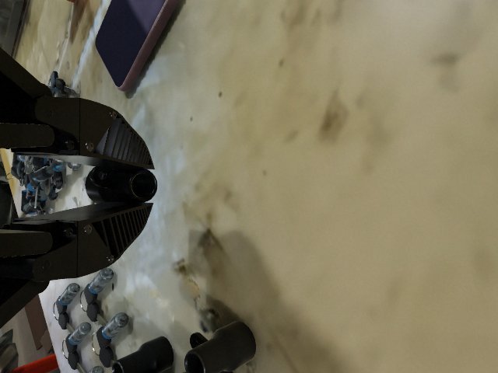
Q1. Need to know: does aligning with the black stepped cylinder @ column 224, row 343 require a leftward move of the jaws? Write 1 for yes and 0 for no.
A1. 0

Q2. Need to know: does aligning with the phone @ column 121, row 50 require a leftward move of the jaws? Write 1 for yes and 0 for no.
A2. 1

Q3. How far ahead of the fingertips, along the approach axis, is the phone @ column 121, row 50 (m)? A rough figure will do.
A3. 0.10 m.

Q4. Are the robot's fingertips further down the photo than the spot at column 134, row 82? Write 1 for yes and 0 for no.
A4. 1.

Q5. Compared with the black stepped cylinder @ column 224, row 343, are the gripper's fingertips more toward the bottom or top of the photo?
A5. Top.

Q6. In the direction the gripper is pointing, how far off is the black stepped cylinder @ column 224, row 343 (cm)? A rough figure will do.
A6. 2 cm.

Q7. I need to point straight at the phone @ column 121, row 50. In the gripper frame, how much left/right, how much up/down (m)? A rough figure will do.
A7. 0.07 m left, 0.12 m up.

